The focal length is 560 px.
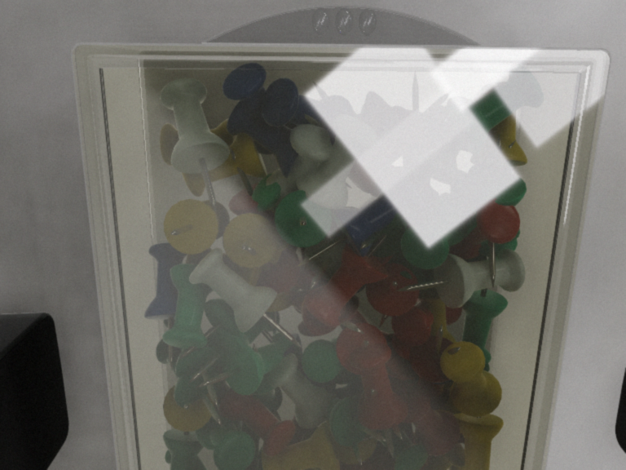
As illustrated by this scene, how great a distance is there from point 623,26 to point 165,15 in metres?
0.076

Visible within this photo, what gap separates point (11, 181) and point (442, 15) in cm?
8.1

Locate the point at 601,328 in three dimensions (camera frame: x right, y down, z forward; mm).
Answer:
(57, 18, 110)

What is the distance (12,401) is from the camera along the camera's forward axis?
0.071m

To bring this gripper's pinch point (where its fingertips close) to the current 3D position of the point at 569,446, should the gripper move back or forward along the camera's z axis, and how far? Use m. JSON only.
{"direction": "forward", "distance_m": 0.021}

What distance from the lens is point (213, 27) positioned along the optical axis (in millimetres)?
93

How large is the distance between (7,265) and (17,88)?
0.108ft

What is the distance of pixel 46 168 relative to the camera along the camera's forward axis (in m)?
0.100

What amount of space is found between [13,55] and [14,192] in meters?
0.024

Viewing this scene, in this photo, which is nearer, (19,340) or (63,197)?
(19,340)

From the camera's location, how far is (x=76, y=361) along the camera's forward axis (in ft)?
0.367

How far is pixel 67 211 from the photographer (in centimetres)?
10.3

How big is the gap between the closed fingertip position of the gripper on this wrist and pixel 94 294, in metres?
0.048

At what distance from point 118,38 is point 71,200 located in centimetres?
3.0

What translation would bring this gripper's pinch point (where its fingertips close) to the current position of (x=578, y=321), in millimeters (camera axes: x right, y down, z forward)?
(47, 0, 13)

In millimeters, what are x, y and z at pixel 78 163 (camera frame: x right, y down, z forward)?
(-42, -13, 100)

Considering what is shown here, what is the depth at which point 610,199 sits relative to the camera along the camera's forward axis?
0.102 m

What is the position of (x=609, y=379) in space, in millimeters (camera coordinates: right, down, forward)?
(60, 29, 114)

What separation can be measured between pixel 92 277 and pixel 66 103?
1.27 inches

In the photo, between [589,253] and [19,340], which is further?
[589,253]

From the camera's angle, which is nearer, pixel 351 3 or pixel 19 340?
pixel 19 340

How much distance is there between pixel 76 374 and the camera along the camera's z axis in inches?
4.43

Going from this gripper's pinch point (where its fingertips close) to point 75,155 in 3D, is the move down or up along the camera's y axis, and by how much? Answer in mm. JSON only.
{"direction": "up", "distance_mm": 31}

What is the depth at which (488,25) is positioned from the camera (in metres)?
0.094

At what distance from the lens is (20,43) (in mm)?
94
